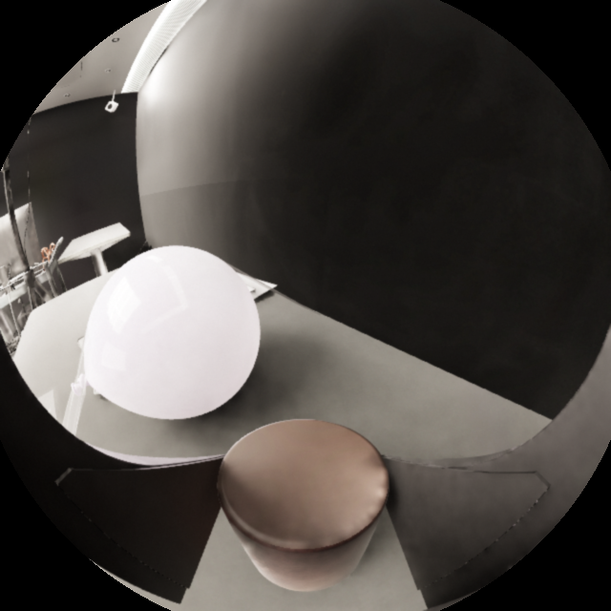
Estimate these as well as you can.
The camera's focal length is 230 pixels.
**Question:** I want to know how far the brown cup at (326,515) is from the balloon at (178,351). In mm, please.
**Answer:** 127 mm.

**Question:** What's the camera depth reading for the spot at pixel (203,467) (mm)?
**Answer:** 64 mm.

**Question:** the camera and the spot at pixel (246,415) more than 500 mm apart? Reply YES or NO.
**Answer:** NO.

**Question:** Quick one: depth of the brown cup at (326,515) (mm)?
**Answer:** 54 mm.

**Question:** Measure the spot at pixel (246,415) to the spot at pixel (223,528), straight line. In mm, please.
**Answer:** 121 mm.

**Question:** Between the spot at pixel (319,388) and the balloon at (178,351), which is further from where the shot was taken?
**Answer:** The spot at pixel (319,388).

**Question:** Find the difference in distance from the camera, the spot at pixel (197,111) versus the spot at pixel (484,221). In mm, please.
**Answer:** 475 mm.

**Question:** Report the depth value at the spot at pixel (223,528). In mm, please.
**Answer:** 113 mm.

